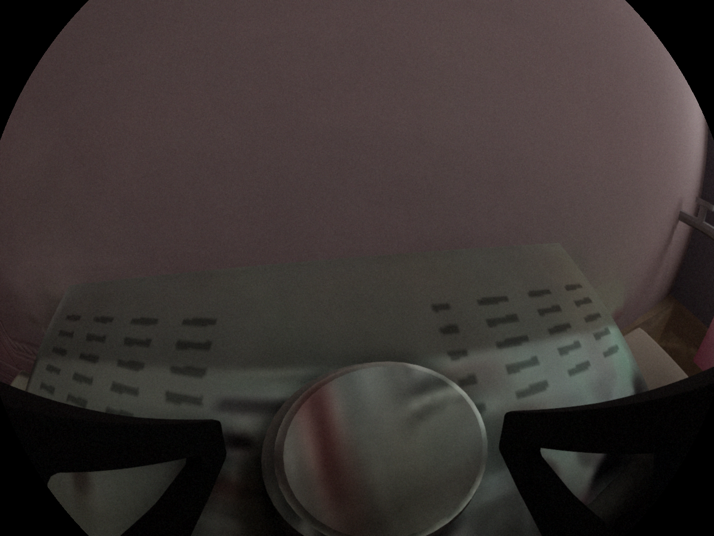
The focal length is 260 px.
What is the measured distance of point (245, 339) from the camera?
0.101 m

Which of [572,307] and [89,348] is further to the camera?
[572,307]

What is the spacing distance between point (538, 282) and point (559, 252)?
0.052m

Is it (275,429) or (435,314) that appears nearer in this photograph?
(275,429)

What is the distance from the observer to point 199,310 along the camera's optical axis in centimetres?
10.9

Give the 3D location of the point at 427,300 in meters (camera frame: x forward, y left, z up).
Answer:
(0.120, -0.033, -0.015)

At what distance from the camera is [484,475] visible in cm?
6.4

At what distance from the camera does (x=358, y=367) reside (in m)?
0.068

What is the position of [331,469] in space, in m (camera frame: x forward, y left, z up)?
(0.047, 0.006, -0.045)

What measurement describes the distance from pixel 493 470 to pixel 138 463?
105 mm

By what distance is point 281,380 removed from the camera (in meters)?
0.090

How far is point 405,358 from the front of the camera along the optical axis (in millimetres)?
99

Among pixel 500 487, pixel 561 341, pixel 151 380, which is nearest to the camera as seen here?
pixel 500 487

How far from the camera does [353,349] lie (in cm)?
10.1

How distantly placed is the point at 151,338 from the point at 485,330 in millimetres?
158

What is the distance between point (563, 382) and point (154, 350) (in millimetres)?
190

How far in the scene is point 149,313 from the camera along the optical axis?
0.104 metres
